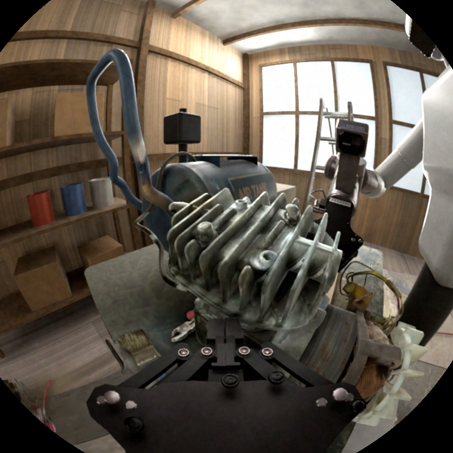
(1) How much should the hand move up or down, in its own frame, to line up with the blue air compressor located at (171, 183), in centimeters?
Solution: Up by 9.4 centimeters.
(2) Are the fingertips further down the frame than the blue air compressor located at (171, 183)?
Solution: Yes.
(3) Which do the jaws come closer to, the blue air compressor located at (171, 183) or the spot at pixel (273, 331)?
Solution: The spot at pixel (273, 331).
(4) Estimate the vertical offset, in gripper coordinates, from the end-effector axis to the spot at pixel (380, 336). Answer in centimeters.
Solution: Down by 6.6 centimeters.
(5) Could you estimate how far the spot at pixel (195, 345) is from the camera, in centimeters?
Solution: 27.6 centimeters.
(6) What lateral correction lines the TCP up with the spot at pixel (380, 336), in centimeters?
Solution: Right by 16.7 centimeters.
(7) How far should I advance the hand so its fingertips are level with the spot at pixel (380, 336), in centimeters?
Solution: 0.9 centimeters.
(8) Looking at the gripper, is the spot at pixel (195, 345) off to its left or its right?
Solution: Left.
